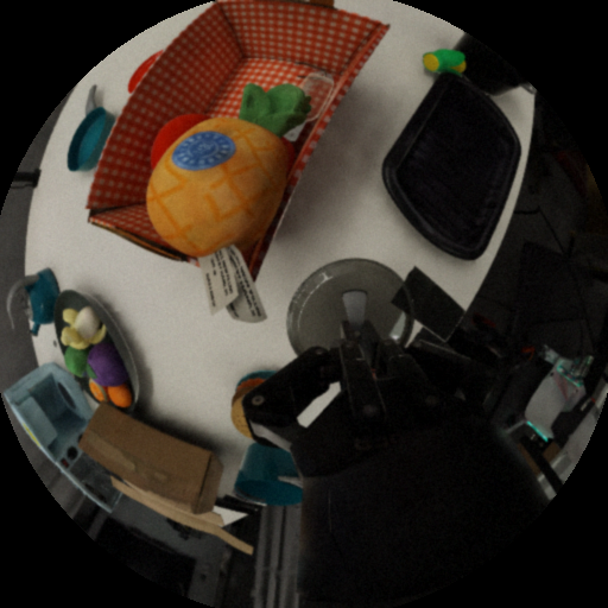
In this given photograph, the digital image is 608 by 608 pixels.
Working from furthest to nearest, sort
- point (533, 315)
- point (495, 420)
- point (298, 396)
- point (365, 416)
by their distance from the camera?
point (495, 420) → point (533, 315) → point (298, 396) → point (365, 416)

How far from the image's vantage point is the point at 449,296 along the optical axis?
9.04 inches

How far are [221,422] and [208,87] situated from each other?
459mm

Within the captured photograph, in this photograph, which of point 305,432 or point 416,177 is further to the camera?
point 416,177

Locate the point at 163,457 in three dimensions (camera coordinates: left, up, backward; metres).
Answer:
(0.211, -0.230, -0.221)

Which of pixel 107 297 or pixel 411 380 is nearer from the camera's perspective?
pixel 411 380

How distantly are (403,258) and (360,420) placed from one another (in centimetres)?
19.9

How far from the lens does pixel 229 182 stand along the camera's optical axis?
0.258 feet

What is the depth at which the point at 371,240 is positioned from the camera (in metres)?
0.215

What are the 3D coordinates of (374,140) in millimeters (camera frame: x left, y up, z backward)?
(-76, 176, -181)

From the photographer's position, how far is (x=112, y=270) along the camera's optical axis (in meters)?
0.229

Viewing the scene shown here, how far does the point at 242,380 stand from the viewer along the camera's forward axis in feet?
0.852

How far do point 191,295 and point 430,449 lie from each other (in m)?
0.263

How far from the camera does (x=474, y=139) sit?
0.533 feet

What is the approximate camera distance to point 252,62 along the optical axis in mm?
137

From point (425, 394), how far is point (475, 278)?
0.788 ft

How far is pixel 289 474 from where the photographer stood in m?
0.248
